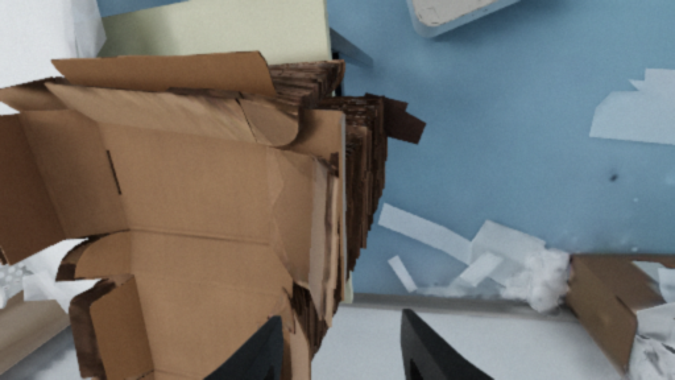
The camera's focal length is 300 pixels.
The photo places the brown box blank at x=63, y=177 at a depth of 8.9 inches.
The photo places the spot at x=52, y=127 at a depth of 8.4 inches.
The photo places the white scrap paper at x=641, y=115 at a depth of 35.5 inches.
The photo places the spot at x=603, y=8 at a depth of 33.2 inches.
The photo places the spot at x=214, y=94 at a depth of 7.3 inches.
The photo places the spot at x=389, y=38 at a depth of 38.3 inches.
